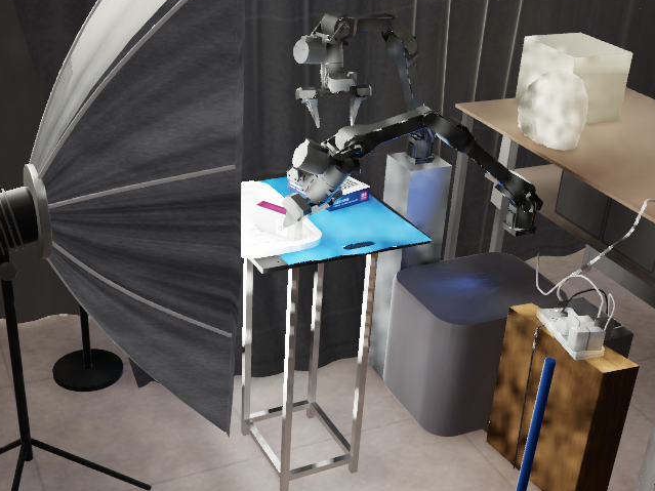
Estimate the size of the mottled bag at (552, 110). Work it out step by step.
Real size ≈ 23.0 cm
Edges: (541, 143), (568, 70)
Size in pixels = sqrt((568 - 541)^2 + (143 - 70)^2) = 78 px
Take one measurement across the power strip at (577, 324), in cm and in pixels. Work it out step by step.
Real size ≈ 10.3 cm
Edges: (558, 342), (588, 315)
Size in pixels = sqrt((588 - 558)^2 + (342 - 315)^2) = 40 px
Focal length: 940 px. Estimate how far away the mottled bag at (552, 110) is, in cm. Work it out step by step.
Depth = focal length * real size / size in pixels = 940 * 23.0 / 78 = 277.2 cm
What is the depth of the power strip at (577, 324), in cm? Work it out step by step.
Depth = focal length * real size / size in pixels = 940 * 10.3 / 40 = 242.1 cm
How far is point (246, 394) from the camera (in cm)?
269.7
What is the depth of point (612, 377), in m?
2.346
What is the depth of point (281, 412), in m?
2.793
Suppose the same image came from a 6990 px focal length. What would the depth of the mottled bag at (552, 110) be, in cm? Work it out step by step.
Depth = focal length * real size / size in pixels = 6990 * 23.0 / 78 = 2061.2 cm
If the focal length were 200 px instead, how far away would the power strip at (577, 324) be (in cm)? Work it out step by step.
Depth = focal length * real size / size in pixels = 200 * 10.3 / 40 = 51.5 cm
